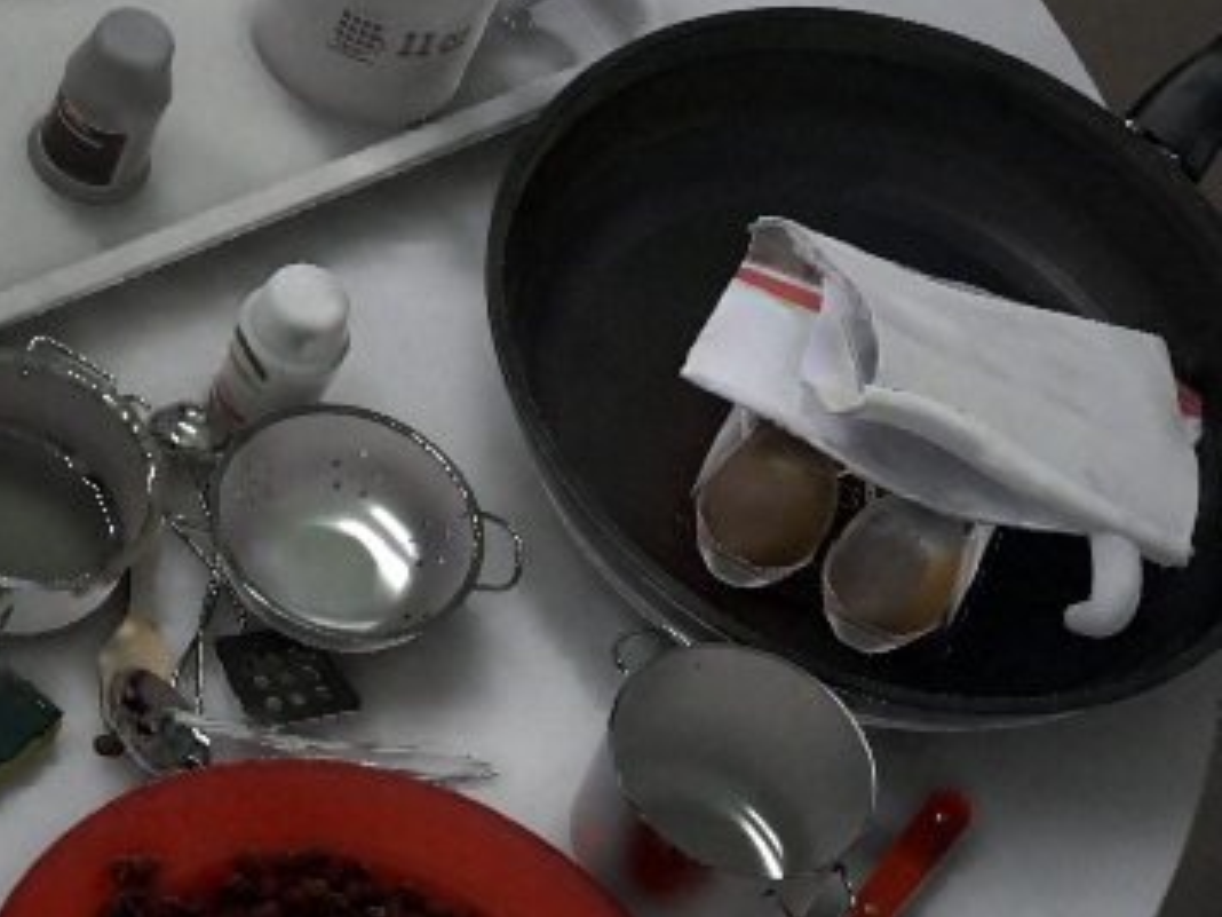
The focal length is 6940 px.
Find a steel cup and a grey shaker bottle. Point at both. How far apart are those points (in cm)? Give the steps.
Steel cup: at (688, 825), depth ≈ 239.0 cm
Grey shaker bottle: at (114, 156), depth ≈ 246.2 cm
Difference in the image plane ≈ 30.6 cm
Depth difference = 246.2 − 239.0 = 7.2 cm
Total distance = √(difference in the image plane² + depth difference²) = √(30.6² + 7.2²) = 31.4 cm
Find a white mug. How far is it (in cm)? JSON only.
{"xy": [393, 5], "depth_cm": 248.3}
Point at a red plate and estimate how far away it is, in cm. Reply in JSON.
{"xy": [417, 839], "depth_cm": 232.9}
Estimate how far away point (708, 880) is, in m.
2.304
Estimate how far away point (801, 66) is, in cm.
256.7
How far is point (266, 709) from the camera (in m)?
2.359
